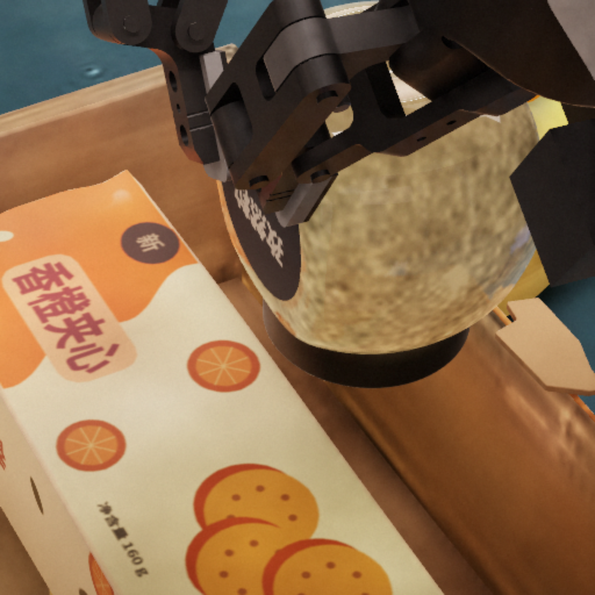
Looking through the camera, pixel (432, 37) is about 48 centimeters away.
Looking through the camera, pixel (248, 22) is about 102 centimeters away.
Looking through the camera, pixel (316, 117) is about 50 centimeters away.
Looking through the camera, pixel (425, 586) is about 62 centimeters away.
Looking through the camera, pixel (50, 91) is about 98 centimeters away.
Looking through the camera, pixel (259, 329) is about 86 centimeters away.
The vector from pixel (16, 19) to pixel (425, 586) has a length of 48 centimeters.
